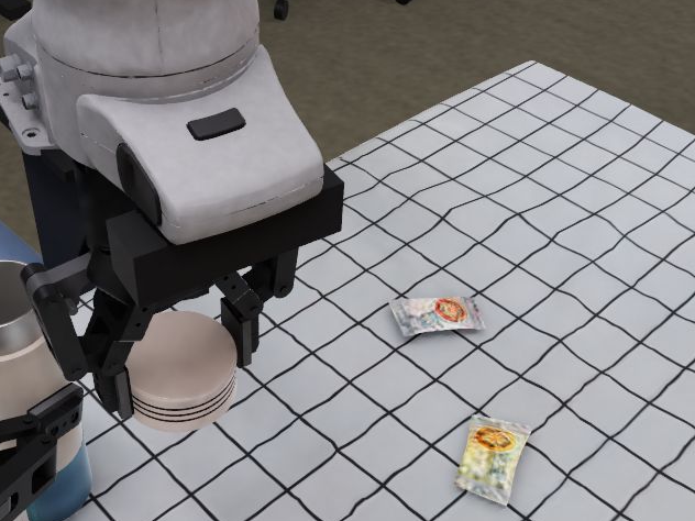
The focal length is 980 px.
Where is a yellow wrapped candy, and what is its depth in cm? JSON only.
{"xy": [484, 462], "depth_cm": 62.1}
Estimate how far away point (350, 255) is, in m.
0.792
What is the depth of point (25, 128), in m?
0.910
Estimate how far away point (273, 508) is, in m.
0.607
